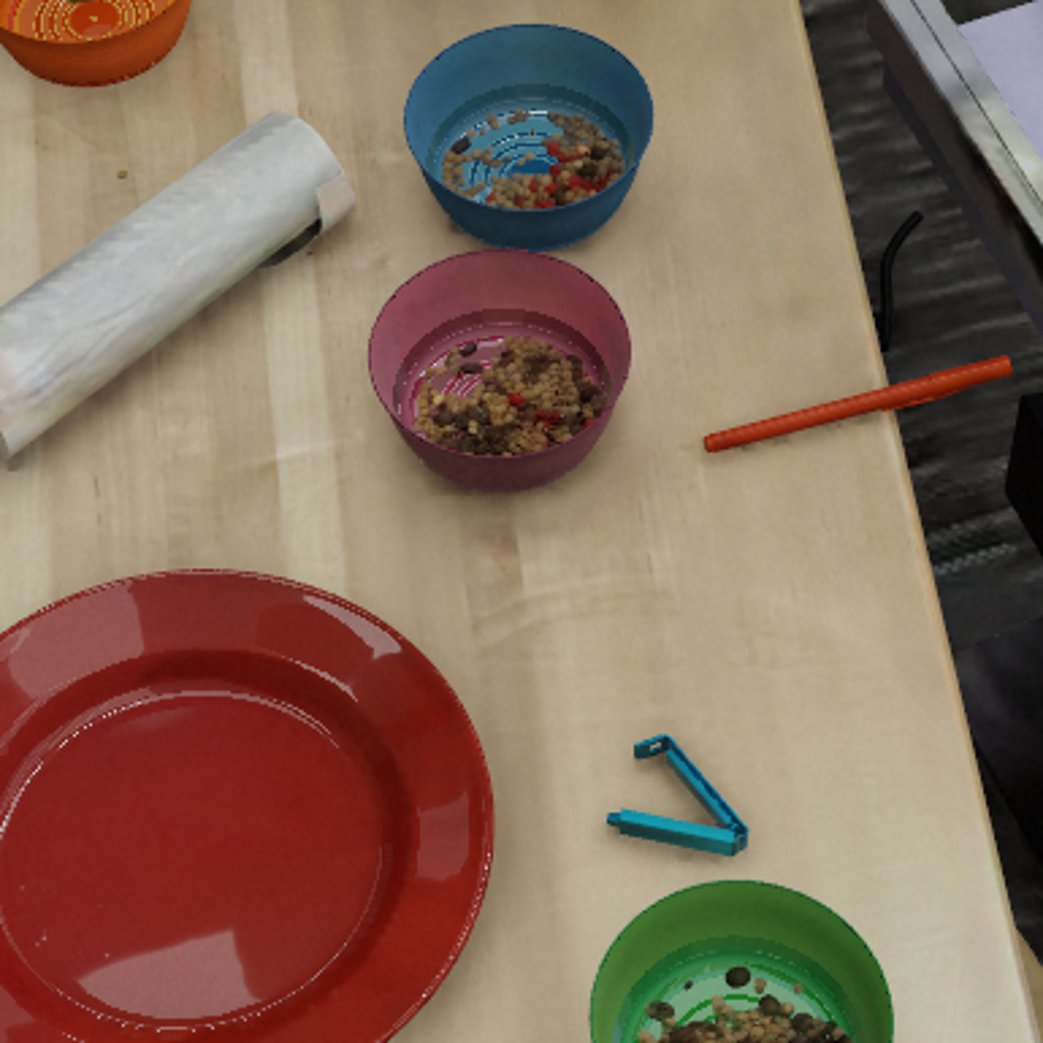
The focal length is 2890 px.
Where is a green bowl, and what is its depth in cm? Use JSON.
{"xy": [781, 917], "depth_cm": 117.2}
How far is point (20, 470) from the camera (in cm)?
133.4
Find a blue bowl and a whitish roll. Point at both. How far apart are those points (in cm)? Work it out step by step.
Blue bowl: at (472, 82), depth ~ 142.4 cm
Whitish roll: at (182, 237), depth ~ 133.7 cm
Difference in the image plane ~ 15.8 cm
Depth difference = 142.4 - 133.7 = 8.7 cm
Straight-line distance = sqrt(difference in the image plane**2 + depth difference**2) = sqrt(15.8**2 + 8.7**2) = 18.0 cm
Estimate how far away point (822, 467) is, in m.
1.326
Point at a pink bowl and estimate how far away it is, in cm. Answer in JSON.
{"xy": [591, 315], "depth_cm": 133.8}
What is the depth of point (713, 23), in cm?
147.3
